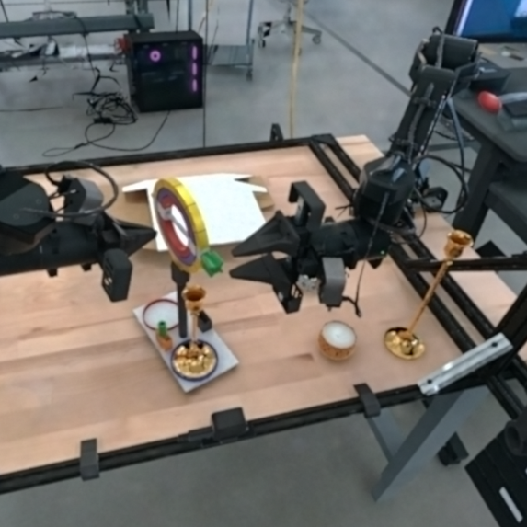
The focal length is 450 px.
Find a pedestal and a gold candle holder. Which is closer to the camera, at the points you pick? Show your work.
Pedestal: at (152, 315), depth ≈ 78.0 cm
Gold candle holder: at (201, 360), depth ≈ 70.3 cm
Depths: 70.3 < 78.0
Closer: gold candle holder
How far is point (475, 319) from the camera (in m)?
0.80
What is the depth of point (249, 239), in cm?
54.0
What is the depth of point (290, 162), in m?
1.18
